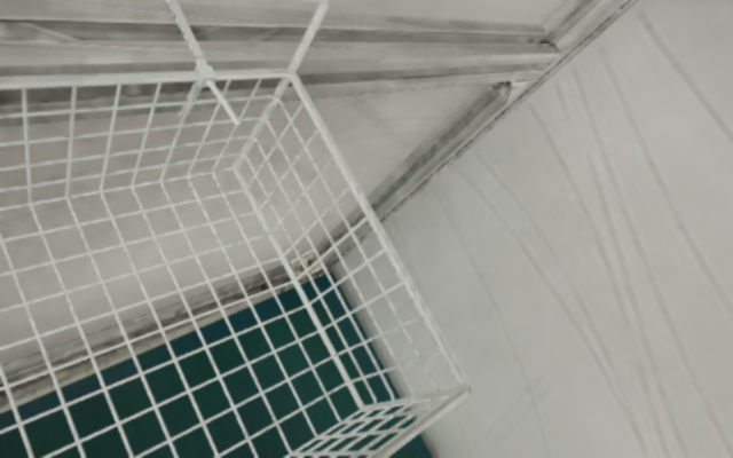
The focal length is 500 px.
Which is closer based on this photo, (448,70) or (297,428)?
(448,70)

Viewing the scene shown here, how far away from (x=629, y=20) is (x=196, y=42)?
32.9cm

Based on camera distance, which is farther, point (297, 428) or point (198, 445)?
point (297, 428)

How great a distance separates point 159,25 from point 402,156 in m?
0.351

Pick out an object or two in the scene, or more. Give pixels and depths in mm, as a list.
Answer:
- white wire basket (202, 76): 184 mm

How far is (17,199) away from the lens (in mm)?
258

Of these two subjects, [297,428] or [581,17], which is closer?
[581,17]

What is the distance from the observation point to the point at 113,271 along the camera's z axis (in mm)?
409

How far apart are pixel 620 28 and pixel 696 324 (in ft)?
0.774

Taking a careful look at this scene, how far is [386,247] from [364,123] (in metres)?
0.225

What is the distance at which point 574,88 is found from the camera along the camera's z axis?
0.414 metres

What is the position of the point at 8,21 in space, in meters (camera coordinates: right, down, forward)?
(-0.111, -0.064, 0.155)

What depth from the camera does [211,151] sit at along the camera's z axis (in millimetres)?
314

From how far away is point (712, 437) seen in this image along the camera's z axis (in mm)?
404

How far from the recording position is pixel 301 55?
21.1 cm

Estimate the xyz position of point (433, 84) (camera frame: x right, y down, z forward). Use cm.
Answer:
(4.2, -9.0, 31.2)

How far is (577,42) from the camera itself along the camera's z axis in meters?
0.379

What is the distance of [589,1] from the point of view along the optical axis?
369 mm
